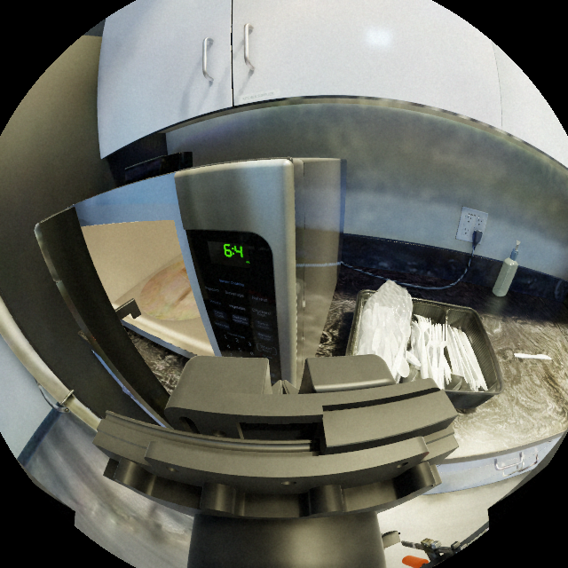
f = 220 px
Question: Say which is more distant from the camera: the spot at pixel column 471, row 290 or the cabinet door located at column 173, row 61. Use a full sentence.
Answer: Comparing how far the spot at pixel column 471, row 290 and the cabinet door located at column 173, row 61 are from the camera, the farther is the spot at pixel column 471, row 290.

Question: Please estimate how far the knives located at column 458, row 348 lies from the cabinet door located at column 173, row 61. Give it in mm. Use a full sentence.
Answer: The real-world distance between the knives located at column 458, row 348 and the cabinet door located at column 173, row 61 is approximately 860 mm.

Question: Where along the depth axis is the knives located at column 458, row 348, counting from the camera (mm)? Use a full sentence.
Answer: In this image, the depth of the knives located at column 458, row 348 is roughly 347 mm.

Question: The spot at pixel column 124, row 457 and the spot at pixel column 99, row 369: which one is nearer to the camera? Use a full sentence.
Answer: Between the spot at pixel column 124, row 457 and the spot at pixel column 99, row 369, the one closer to the camera is the spot at pixel column 124, row 457.

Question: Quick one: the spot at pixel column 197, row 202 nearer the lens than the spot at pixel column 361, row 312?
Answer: Yes.

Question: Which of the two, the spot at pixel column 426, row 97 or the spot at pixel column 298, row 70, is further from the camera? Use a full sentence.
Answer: Of the two, the spot at pixel column 426, row 97 and the spot at pixel column 298, row 70, the farther is the spot at pixel column 298, row 70.

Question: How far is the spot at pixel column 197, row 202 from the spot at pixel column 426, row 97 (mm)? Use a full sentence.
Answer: The spot at pixel column 197, row 202 and the spot at pixel column 426, row 97 sit about 368 mm from each other.

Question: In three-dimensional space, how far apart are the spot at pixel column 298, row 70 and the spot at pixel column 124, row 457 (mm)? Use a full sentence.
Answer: A straight line from the spot at pixel column 298, row 70 to the spot at pixel column 124, row 457 would be 439 mm long.

